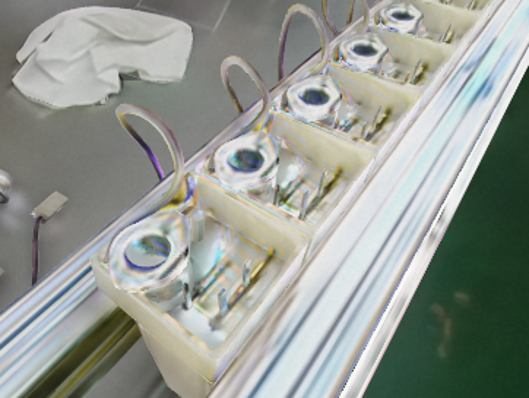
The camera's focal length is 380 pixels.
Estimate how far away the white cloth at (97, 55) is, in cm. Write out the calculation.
True span ≈ 20.9 cm
Opposite edges: (17, 62), (189, 48)
Apparent span = √((189 − 17)² + (62 − 48)²) = 173 px
Depth = focal length × true span / apparent span = 380 × 20.9 / 173 = 45.9 cm
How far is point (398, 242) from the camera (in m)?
0.14
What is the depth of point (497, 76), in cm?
20.8
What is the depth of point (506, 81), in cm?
20.5
